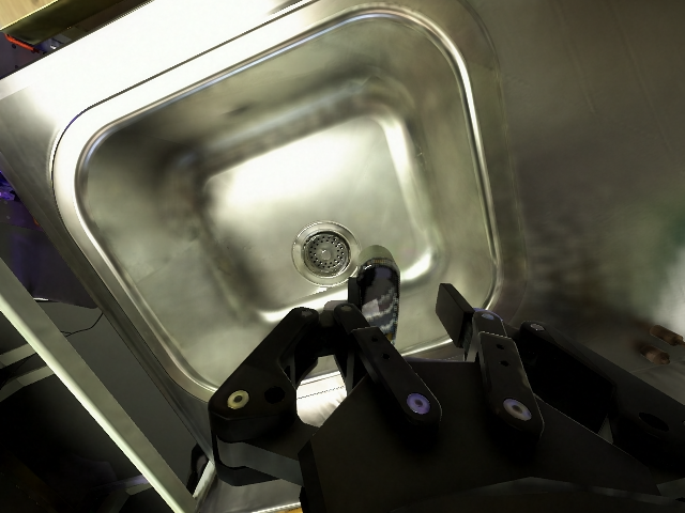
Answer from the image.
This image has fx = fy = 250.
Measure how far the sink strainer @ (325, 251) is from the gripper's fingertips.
29.2 cm.

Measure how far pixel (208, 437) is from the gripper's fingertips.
39.2 cm.

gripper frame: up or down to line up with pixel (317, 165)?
Up.

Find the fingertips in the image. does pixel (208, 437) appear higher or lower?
Lower.

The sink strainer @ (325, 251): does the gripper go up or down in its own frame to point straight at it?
Down.

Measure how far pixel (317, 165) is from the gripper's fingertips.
28.9 cm.

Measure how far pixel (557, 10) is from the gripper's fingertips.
27.2 cm.

